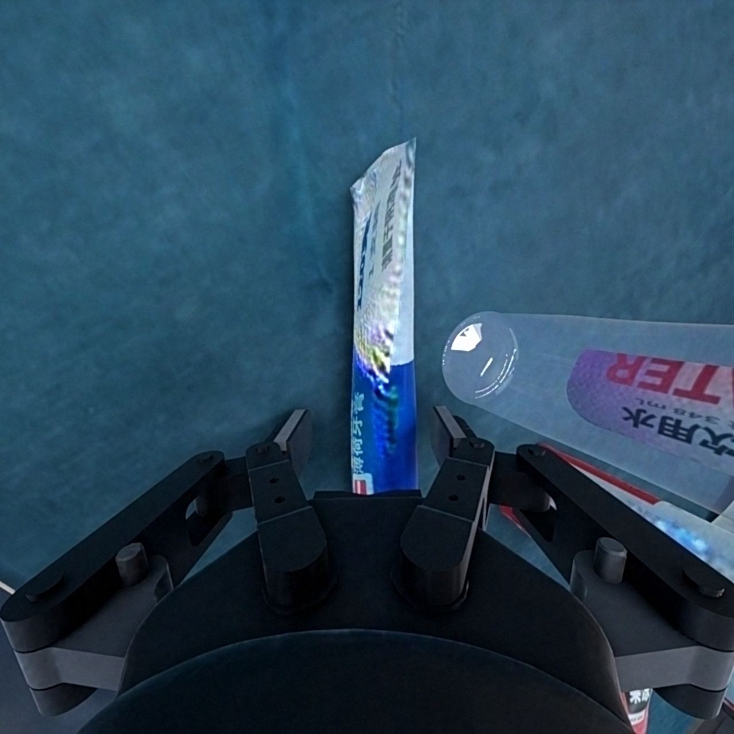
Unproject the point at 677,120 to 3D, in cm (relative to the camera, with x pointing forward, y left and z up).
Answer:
(20.5, -21.4, 17.0)

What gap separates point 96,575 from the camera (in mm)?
62

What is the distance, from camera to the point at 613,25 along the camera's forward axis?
174 mm

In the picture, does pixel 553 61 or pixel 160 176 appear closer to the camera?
pixel 160 176

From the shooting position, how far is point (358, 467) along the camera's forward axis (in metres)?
0.148

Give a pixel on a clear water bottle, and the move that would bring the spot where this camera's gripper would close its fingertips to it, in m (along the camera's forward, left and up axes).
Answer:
(617, 418), offset (-0.061, -0.076, 0.015)

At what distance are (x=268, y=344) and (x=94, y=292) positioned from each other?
0.070m

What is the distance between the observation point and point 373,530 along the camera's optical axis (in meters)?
0.071

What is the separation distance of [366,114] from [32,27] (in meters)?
0.121

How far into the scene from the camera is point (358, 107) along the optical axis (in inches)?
5.47

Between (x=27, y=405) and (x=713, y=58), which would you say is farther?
(x=713, y=58)

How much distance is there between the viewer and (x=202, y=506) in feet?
0.335

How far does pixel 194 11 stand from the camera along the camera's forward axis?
0.114 m

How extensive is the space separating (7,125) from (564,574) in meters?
0.230

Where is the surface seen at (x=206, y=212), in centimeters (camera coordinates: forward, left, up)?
(12.8, 6.9, 6.6)

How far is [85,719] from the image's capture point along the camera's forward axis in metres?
0.237

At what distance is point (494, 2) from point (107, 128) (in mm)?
191

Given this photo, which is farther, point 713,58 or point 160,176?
point 713,58
